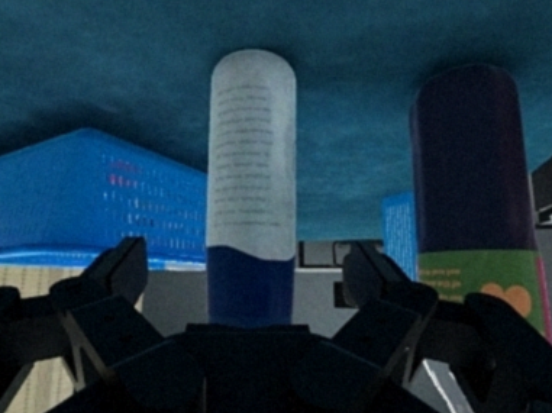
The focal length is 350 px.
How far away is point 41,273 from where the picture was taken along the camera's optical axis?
1120 millimetres

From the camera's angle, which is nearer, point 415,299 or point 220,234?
point 415,299

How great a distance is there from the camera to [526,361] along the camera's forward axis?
0.078 m

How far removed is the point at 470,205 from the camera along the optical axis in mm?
184

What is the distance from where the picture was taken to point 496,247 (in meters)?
0.176

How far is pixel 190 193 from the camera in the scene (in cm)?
36.8

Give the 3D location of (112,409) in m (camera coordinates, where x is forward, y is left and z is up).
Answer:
(0.061, 0.029, -0.036)

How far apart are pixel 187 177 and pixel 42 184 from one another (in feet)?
0.443

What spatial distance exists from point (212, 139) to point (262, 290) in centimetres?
8.5

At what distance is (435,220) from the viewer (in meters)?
0.195

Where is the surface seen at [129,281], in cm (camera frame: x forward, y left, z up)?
(12.4, 5.3, -2.7)

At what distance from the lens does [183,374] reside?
5.9cm

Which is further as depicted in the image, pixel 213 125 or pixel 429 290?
pixel 213 125

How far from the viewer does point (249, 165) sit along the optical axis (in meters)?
0.177

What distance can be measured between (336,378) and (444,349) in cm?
5.9

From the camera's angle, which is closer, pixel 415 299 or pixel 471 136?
pixel 415 299

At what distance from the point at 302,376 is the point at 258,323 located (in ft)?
0.356
